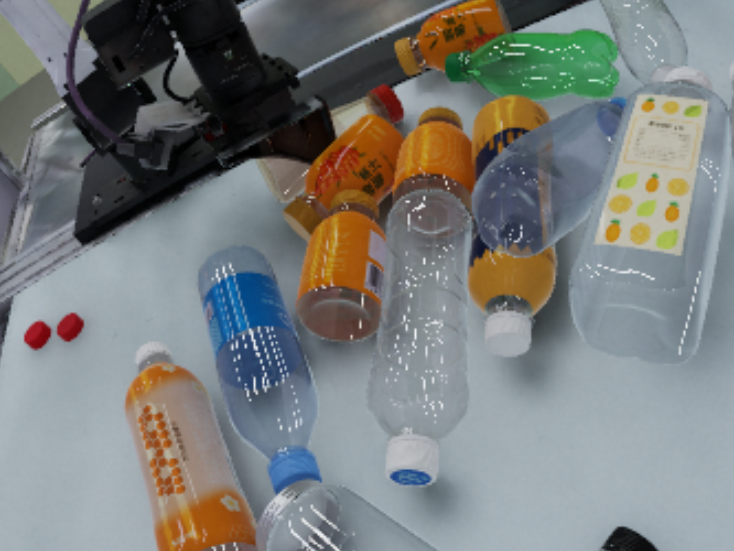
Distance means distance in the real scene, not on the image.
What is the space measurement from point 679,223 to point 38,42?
2.097 ft

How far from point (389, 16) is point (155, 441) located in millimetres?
634

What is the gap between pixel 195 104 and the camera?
58.2cm

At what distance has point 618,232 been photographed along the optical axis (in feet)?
1.22

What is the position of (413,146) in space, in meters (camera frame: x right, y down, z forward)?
(0.037, -0.101, 0.528)

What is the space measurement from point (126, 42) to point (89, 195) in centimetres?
38.1

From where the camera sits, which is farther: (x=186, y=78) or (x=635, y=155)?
(x=186, y=78)

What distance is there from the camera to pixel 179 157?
76.5cm

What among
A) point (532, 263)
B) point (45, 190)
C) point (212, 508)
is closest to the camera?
point (212, 508)

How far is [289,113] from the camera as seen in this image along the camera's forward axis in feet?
1.85

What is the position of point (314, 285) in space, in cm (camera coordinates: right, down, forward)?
(-3.7, 0.7, 47.1)

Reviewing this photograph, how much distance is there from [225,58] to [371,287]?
0.759 feet

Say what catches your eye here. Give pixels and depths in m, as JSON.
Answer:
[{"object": "blue plastic bottle", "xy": [278, 411], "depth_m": 0.426}, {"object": "clear plastic bottle", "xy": [567, 184], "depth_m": 0.392}, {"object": "orange plastic bottle", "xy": [336, 254], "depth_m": 0.482}]

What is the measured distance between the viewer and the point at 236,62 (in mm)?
545

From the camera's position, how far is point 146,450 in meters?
0.43

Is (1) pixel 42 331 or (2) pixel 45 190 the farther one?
(2) pixel 45 190

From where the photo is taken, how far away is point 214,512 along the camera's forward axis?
38.5 centimetres

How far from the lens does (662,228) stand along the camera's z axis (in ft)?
1.19
